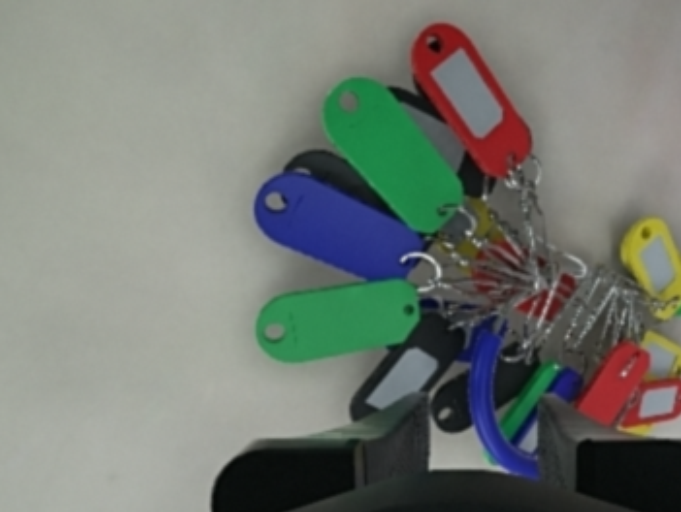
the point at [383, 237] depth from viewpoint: 15 cm
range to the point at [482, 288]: 16 cm
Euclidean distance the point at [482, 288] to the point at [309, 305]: 6 cm
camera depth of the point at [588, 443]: 7 cm
